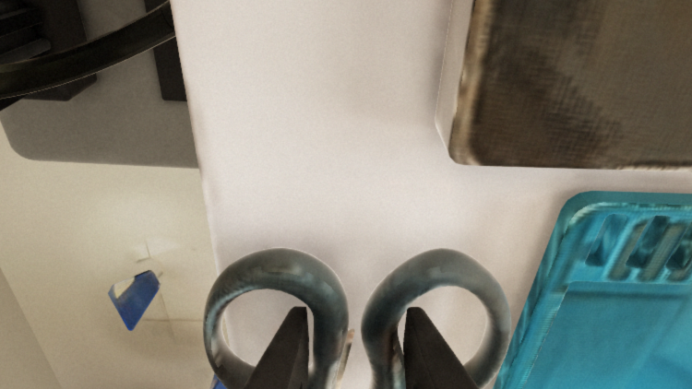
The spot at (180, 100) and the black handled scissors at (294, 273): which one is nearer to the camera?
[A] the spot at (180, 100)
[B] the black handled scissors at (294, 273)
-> B
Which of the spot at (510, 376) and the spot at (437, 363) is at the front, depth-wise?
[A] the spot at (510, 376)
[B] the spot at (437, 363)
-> B
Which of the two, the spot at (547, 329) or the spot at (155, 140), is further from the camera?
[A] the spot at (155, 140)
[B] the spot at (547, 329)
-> A
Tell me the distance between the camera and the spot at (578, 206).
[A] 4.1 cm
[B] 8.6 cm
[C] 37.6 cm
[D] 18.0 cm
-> B
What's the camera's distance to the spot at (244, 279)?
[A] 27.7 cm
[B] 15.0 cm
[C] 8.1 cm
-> C
